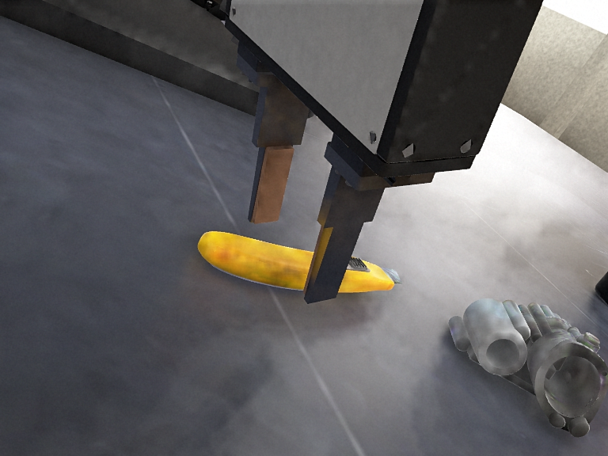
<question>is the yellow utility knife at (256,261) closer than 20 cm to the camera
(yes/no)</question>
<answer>No.</answer>
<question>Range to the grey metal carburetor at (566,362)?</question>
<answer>It's 37.4 cm away.</answer>
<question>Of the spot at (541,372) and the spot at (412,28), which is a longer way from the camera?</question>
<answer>the spot at (541,372)</answer>
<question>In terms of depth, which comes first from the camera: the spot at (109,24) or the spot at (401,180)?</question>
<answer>That's the spot at (401,180).</answer>
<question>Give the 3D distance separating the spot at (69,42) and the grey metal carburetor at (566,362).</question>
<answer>Around 41.6 cm.</answer>
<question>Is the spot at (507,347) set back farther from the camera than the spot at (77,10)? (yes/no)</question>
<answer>No.</answer>
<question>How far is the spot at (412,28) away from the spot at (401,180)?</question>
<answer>Roughly 5.4 cm in a straight line.</answer>
